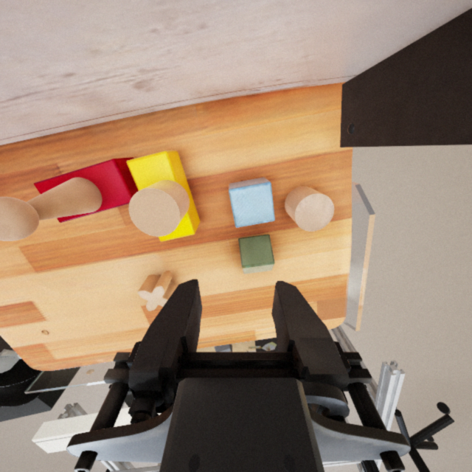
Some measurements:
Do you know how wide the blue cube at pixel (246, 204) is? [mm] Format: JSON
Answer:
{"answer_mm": 30}
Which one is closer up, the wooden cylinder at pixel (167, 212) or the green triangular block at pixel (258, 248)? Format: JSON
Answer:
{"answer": "wooden cylinder"}
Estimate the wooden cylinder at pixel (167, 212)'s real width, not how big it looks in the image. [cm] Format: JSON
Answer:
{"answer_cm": 3.8}
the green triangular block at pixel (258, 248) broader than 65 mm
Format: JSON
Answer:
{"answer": false}
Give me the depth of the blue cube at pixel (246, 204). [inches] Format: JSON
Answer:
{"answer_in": 5.6}
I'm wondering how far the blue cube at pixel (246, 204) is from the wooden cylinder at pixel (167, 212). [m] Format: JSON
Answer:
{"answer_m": 0.056}
